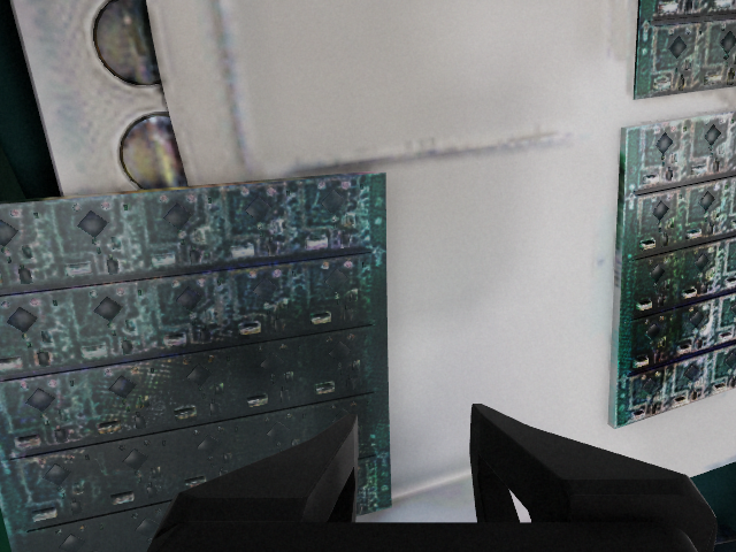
Question: Which one's further back, the spot at (x=142, y=400) or the spot at (x=599, y=283)? Answer in a sentence.
Answer: The farther one is the spot at (x=599, y=283).

Question: If I'm looking through this camera, how far away is the spot at (x=324, y=322)? Answer in a sentence.
Answer: I'd say 0.196m.

Question: Tell me the depth offset from the spot at (x=116, y=297) to the spot at (x=638, y=73). Tell me briefly.
Answer: Roughly 0.033m.

